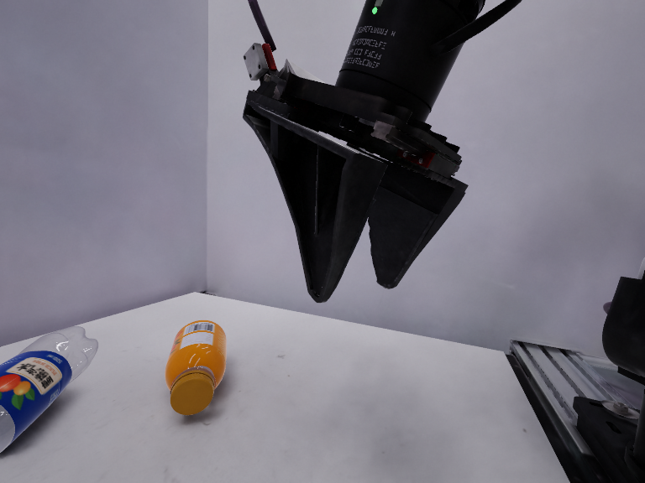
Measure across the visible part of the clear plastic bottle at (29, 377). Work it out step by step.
Physical size ≈ 5.9 cm
Opposite edges: (11, 359), (53, 401)
Size in pixels = sqrt((53 - 11)^2 + (401 - 359)^2) = 59 px
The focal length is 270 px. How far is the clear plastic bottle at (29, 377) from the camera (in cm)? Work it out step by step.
Depth = focal length * physical size / size in pixels = 270 * 5.9 / 59 = 27.0 cm
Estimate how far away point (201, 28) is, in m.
0.702
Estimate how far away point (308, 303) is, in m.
0.657
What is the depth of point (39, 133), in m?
0.436
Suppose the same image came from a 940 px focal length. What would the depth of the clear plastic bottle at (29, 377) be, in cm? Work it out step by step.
Depth = focal length * physical size / size in pixels = 940 * 5.9 / 59 = 94.0 cm
